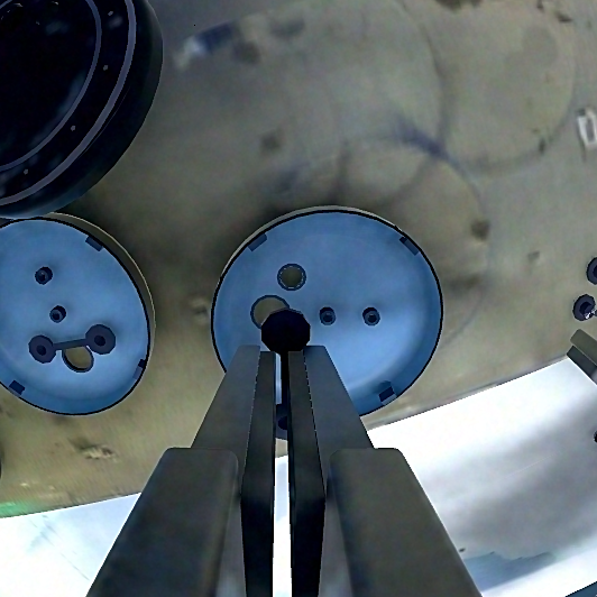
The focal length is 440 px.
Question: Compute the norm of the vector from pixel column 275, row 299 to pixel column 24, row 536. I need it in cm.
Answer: Roughly 19.3 centimeters in a straight line.

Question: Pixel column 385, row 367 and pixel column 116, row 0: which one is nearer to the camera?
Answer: It looks like pixel column 116, row 0 is nearer.

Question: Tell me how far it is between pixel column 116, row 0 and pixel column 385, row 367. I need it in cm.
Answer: Straight line: 12.5 centimeters.

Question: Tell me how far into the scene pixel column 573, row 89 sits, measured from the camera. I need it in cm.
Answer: The camera is 10.9 centimeters from pixel column 573, row 89.

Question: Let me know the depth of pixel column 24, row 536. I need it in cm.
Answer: Around 17.8 centimeters.

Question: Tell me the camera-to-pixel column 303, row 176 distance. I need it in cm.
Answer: About 11.7 centimeters from the camera.

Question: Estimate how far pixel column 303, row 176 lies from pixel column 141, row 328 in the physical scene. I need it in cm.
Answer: Close to 6.5 centimeters.

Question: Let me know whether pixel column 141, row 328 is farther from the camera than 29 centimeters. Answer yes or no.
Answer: No.

